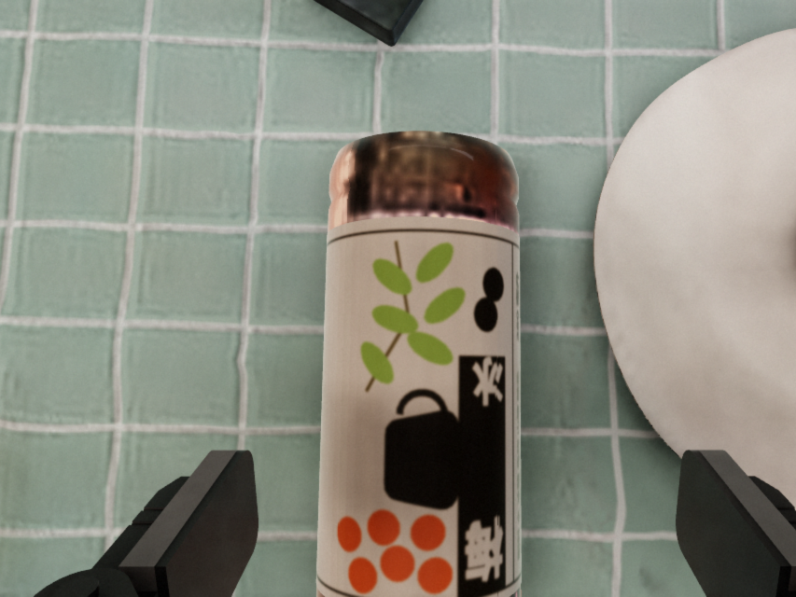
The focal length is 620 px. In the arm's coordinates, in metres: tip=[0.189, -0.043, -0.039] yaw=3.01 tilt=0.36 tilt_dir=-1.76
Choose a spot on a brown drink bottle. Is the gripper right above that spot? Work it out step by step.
Brown drink bottle: at (442, 302)
Where the gripper would land: (460, 451)
Gap right in the image ≈ -0.005 m
Gap up in the image ≈ 0.041 m
Image right, in the arm's axes = (cos(yaw), sin(yaw)) = (cos(3.01), sin(3.01)) = (-0.991, 0.131)
Image up, in the arm's axes = (-sin(yaw), cos(yaw)) = (-0.131, -0.991)
Move = gap right · image right + gap up · image up = -0.005 · (-0.991, 0.131) + 0.041 · (-0.131, -0.991) = (0.000, -0.041) m
New position = tip + move = (0.189, -0.043) + (0.000, -0.041) = (0.189, -0.084) m
Distance to move = √(0.000² + (-0.041)²) = 0.041 m
Lined up (within 0.02 m)? 0.041 ≥ 0.02, so no
